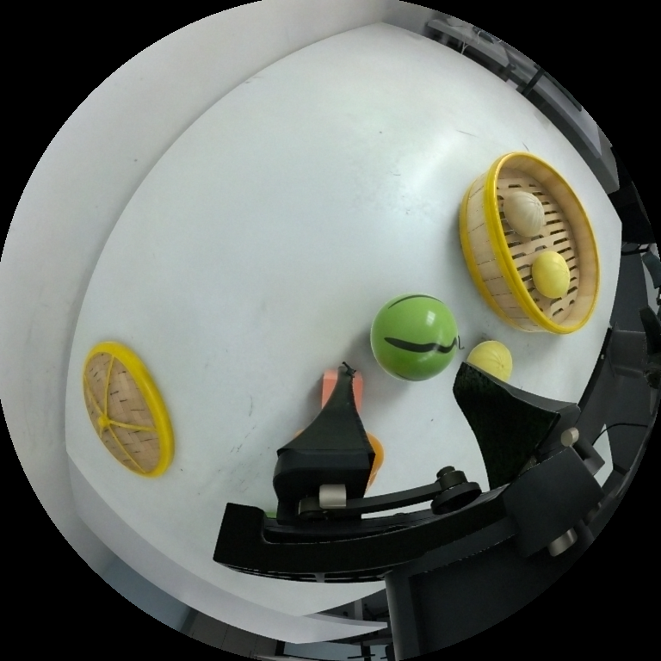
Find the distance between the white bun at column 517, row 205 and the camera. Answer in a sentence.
The depth at the white bun at column 517, row 205 is 162 mm.

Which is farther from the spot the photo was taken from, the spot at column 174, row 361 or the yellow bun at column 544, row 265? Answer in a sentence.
In terms of distance to the camera, between the spot at column 174, row 361 and the yellow bun at column 544, row 265 the larger belongs to the spot at column 174, row 361.

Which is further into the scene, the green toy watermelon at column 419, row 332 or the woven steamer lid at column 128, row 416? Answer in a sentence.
Looking at the green toy watermelon at column 419, row 332 and the woven steamer lid at column 128, row 416, the one further back is the woven steamer lid.

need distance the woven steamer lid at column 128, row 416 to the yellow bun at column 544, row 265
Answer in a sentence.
As the crow flies, the woven steamer lid at column 128, row 416 to the yellow bun at column 544, row 265 is 540 mm.

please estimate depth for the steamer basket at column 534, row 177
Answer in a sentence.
Looking through the camera, the steamer basket at column 534, row 177 is about 179 mm away.

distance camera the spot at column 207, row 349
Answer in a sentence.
Looking through the camera, the spot at column 207, row 349 is about 234 mm away.

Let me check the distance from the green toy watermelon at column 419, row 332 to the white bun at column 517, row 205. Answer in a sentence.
The straight-line distance between the green toy watermelon at column 419, row 332 and the white bun at column 517, row 205 is 188 mm.

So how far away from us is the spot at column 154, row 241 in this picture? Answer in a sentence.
As far as I can tell, the spot at column 154, row 241 is 227 mm from the camera.

